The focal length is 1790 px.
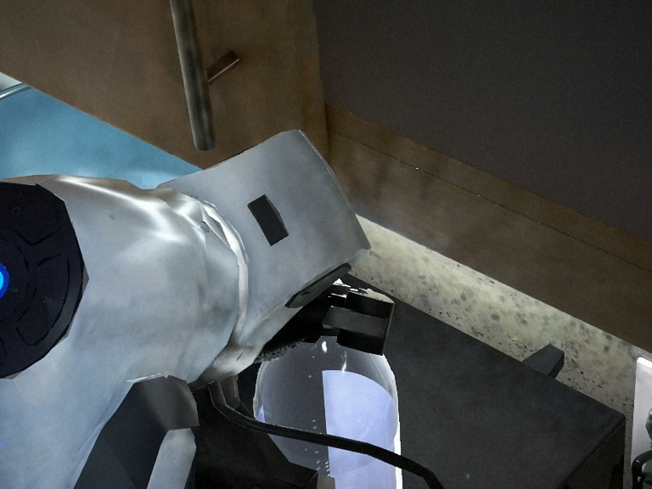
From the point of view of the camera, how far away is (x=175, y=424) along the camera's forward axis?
0.684 meters

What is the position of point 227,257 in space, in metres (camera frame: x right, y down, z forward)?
(-0.040, 0.005, 0.736)

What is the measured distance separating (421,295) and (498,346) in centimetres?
7.7

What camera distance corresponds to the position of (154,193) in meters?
0.740

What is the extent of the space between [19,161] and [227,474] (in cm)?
65.0

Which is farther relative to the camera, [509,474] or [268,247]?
[509,474]

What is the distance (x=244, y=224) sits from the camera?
756 mm

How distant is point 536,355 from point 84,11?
487 millimetres

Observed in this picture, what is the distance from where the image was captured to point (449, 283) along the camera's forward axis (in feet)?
4.600

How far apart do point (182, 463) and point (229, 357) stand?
69mm

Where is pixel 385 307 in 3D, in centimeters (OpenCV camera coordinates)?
(2.8, 3.0, 85.7)

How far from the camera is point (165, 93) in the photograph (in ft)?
3.156

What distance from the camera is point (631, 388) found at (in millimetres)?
1326

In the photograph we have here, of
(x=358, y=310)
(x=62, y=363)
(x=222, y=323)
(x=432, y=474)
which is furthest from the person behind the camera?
(x=358, y=310)

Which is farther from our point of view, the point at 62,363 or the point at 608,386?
the point at 608,386

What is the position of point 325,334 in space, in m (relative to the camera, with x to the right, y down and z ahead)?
(0.000, 0.045, 0.906)

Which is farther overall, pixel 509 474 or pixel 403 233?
pixel 509 474

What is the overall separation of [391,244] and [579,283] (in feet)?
1.880

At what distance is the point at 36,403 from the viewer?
0.638m

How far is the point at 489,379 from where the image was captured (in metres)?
1.271

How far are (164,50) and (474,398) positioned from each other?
0.426 m

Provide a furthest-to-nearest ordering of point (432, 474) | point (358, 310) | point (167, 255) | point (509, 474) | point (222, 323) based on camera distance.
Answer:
point (509, 474) → point (358, 310) → point (432, 474) → point (222, 323) → point (167, 255)

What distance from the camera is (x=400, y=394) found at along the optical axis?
126.7 cm
